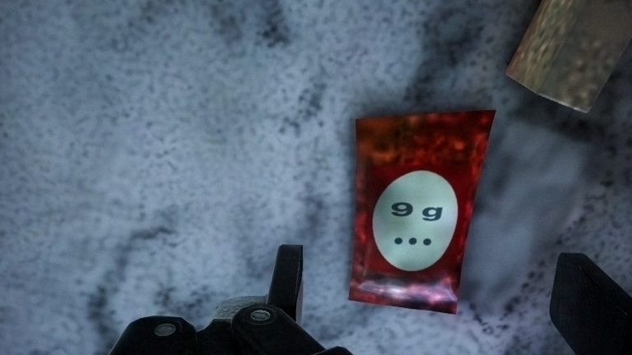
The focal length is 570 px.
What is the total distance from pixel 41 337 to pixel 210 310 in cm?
5.9

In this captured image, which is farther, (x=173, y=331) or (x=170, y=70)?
(x=170, y=70)

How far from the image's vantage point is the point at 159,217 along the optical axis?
0.176 m

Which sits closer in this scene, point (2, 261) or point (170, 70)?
point (170, 70)

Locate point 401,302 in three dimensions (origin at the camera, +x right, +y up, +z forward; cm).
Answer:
(2.8, -4.1, 18.5)

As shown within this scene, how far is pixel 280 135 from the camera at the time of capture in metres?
0.166

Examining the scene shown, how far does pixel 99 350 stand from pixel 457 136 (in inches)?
5.47

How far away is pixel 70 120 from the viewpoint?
16.4 cm

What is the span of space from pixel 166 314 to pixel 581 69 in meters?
0.144

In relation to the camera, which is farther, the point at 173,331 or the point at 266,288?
the point at 266,288

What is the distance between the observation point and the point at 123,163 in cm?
16.9

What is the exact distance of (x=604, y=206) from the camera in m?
0.176

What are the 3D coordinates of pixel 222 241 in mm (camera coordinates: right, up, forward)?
(-30, -20, 179)

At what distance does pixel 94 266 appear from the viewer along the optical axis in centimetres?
18.2

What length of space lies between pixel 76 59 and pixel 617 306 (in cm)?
15.1

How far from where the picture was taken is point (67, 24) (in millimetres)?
154

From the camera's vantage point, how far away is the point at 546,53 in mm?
138
